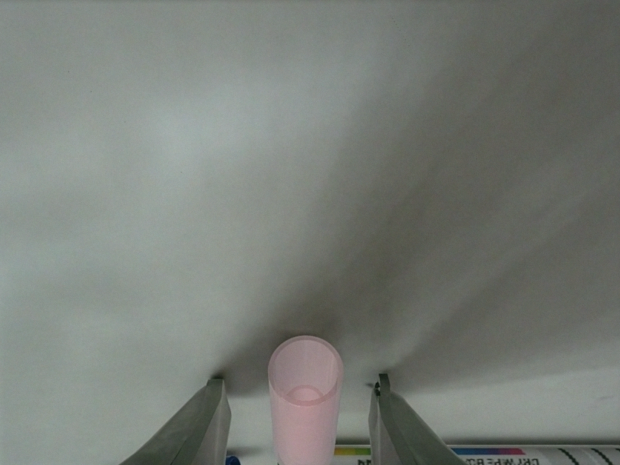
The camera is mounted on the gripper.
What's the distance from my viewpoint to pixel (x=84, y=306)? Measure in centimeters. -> It's 9.0 centimeters away.
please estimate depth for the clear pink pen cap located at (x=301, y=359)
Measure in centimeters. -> Roughly 10.3 centimeters from the viewpoint.
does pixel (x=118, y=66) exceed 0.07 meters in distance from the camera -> no
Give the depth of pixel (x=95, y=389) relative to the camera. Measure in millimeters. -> 117 millimeters from the camera.
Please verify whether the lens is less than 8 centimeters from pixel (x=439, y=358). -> no
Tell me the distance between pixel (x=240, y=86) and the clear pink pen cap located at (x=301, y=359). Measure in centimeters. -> Best guess: 6.0 centimeters.
